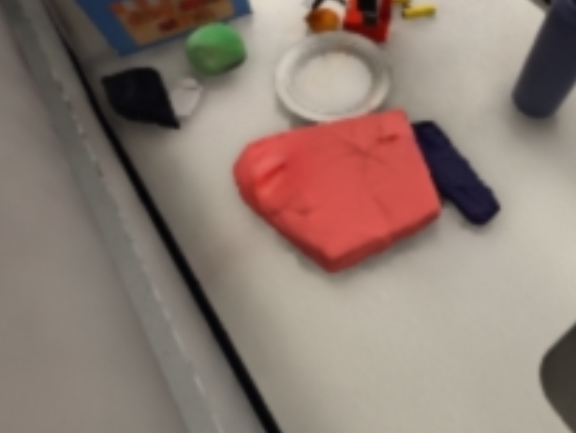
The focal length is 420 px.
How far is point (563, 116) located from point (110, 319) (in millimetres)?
537

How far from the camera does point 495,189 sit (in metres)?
0.46

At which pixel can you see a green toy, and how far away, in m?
(203, 49), 0.560 m

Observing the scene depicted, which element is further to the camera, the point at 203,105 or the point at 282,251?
the point at 203,105

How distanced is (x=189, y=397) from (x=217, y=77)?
0.40 m

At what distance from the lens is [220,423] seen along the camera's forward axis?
0.36 meters

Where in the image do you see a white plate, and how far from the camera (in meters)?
(310,71), 0.570 meters

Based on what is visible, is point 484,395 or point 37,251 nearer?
point 37,251

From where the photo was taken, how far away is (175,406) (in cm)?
36.2

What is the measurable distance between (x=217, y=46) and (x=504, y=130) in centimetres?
39.4

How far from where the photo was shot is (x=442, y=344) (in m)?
0.42

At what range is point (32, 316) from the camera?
268 mm

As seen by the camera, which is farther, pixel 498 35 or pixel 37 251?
pixel 498 35

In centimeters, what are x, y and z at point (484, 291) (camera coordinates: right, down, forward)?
(21.8, 7.8, 42.8)

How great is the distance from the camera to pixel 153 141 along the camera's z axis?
0.58 metres

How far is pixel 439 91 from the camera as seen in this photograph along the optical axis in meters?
0.52

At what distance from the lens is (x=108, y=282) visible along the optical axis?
0.38 metres

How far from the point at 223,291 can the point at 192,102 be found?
25.1 cm

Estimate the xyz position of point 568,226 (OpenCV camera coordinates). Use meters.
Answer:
(0.331, 0.012, 0.428)
